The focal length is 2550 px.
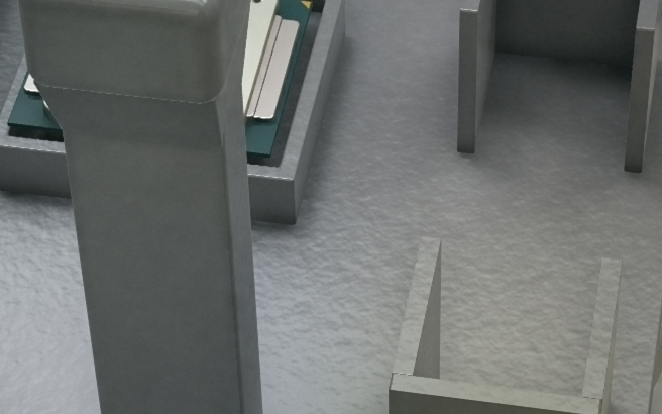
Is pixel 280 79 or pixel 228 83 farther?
pixel 280 79

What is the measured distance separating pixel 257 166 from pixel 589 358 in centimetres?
9.5

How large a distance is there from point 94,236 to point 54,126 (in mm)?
120

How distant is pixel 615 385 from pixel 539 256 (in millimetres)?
34

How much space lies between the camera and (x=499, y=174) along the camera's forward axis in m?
0.506

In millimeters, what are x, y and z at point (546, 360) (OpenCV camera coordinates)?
(40, 28, 473)

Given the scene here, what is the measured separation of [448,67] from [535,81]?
0.72 inches

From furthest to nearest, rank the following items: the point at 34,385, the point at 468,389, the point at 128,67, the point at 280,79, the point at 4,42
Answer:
the point at 4,42
the point at 280,79
the point at 34,385
the point at 468,389
the point at 128,67

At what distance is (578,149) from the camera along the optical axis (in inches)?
20.10

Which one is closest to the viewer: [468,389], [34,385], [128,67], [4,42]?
[128,67]

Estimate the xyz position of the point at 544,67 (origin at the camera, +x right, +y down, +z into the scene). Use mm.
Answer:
(44, -29, 528)

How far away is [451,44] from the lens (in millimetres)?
533

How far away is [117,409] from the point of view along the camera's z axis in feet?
1.343

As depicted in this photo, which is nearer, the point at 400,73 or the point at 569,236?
the point at 569,236

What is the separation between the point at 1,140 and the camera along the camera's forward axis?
0.498 metres

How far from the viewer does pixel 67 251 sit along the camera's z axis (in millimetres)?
494

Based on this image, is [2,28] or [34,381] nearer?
[34,381]

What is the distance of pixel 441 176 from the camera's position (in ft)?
1.661

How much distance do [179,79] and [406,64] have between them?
0.188m

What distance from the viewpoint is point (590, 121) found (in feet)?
1.693

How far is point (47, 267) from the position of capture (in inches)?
19.36

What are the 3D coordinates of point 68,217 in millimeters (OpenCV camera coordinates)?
(-52, 2, 501)

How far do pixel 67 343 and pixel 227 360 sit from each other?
8.9cm
